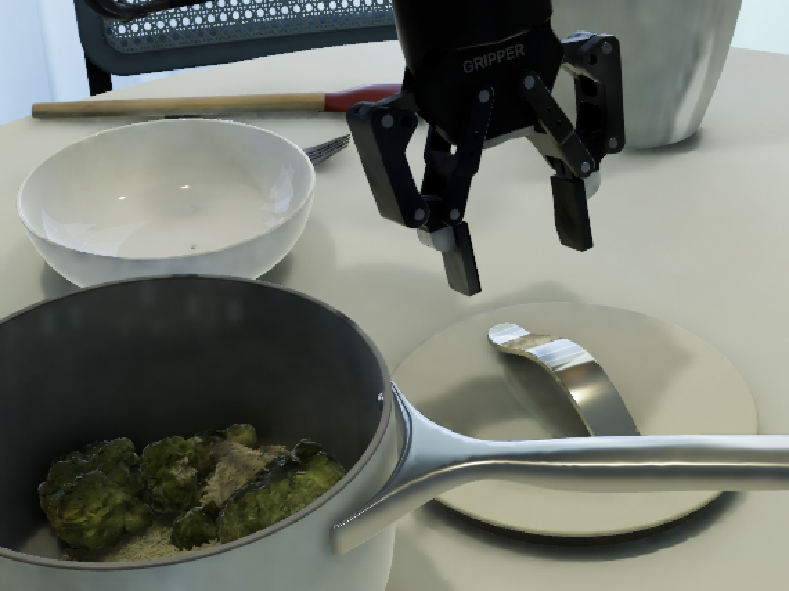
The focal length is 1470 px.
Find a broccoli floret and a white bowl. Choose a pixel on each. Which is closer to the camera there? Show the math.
Broccoli floret: pixel (112, 483), depth: about 68.4 cm
White bowl: pixel (115, 224), depth: about 94.8 cm
Depths: 68.4 < 94.8
Answer: broccoli floret
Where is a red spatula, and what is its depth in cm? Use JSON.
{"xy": [357, 93], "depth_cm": 110.8}
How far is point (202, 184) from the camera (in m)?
0.979
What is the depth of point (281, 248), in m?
0.880
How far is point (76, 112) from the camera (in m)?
1.092
